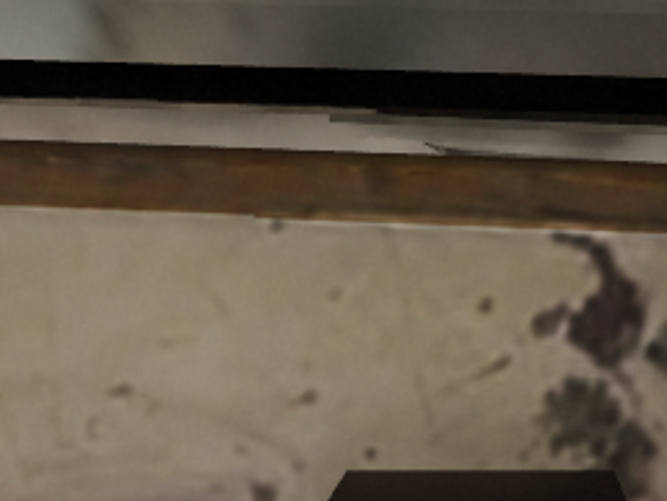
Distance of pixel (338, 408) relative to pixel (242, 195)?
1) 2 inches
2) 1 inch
1)
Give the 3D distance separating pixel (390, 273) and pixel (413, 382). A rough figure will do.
1 inch
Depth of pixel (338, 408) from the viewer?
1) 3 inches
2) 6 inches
2)
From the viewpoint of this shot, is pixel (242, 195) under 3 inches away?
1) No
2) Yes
1)
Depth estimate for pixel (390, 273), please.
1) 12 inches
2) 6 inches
2)
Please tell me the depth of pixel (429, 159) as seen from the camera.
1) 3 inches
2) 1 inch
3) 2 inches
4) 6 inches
4)
